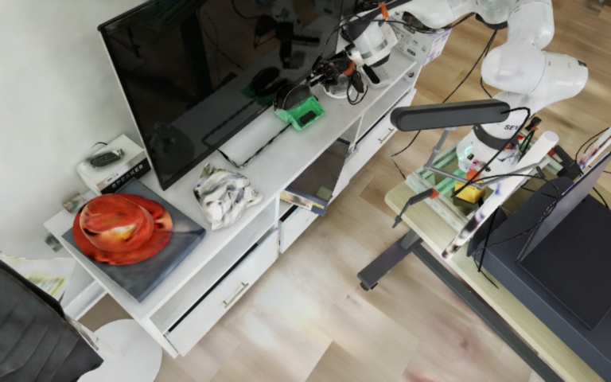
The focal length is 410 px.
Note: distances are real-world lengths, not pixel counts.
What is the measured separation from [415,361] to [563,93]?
119.7 centimetres

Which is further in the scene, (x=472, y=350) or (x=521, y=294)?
(x=472, y=350)

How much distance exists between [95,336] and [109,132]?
2.199ft

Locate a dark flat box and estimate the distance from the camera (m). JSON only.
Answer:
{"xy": [161, 266], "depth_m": 1.167}

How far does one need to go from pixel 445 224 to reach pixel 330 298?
0.77m

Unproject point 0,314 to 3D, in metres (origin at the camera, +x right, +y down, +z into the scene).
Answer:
(-0.558, 0.226, 0.742)

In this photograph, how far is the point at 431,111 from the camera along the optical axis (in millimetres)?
561

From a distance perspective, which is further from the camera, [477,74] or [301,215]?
[477,74]

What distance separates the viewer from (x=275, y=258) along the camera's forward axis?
175.9 centimetres

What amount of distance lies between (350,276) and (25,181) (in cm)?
131.9

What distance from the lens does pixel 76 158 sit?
123.1 cm

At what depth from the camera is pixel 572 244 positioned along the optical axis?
3.701ft

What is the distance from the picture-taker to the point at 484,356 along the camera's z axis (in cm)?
174.3

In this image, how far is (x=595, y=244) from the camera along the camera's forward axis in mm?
1135

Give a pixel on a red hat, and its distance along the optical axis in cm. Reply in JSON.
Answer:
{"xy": [138, 239], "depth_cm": 116.1}

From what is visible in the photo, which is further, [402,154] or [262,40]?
[402,154]

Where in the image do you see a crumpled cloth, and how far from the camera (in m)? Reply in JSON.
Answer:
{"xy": [227, 189], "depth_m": 1.249}

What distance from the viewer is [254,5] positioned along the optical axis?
1162mm

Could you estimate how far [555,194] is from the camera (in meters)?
1.24

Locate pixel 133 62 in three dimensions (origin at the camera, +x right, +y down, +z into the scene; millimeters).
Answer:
(-396, -296, 933)

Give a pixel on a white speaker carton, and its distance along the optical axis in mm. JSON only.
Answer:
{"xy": [127, 163], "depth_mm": 1270}
